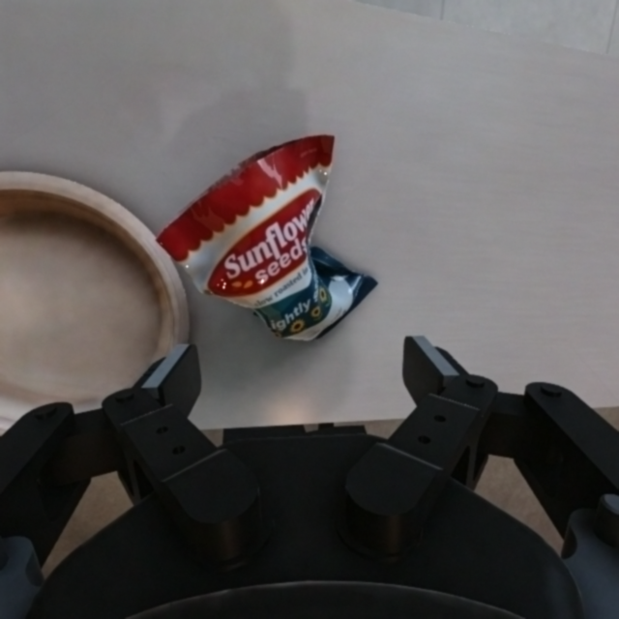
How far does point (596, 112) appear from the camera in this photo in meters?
0.36

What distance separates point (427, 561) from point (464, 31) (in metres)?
0.41

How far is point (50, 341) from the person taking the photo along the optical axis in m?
0.30

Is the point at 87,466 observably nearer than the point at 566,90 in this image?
Yes

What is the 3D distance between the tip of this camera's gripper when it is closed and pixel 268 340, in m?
0.19

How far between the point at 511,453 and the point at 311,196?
0.20 m

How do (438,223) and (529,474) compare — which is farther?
(438,223)

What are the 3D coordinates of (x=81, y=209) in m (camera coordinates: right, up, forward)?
(-0.176, 0.077, 0.273)

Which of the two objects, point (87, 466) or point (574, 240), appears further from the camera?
point (574, 240)

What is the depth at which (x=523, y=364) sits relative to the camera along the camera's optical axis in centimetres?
41.3

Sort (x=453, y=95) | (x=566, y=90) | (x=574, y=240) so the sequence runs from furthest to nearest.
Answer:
(x=574, y=240), (x=566, y=90), (x=453, y=95)

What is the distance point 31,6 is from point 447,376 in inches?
14.44

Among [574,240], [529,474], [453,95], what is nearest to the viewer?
[529,474]

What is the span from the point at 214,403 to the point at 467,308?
0.28 meters

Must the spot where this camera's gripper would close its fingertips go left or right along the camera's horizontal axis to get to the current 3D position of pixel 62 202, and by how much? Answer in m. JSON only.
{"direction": "left", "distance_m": 0.185}

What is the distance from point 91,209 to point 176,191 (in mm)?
65

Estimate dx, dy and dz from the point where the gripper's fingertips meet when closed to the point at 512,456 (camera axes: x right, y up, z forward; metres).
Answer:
(0.060, -0.021, -0.054)

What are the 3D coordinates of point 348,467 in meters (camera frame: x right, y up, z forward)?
(0.008, -0.033, 0.074)

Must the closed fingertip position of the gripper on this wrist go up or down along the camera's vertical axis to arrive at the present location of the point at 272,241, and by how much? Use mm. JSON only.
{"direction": "up", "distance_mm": 64}

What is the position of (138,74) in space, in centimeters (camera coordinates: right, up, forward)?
(-13.2, 18.2, 27.4)

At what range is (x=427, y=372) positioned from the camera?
0.392 feet

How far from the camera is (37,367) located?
306mm

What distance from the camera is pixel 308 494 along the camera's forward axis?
67mm

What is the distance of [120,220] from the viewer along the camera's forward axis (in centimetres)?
27.3

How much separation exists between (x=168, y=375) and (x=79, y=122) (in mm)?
265

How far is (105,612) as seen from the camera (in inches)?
1.93

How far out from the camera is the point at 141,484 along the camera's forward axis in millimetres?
83
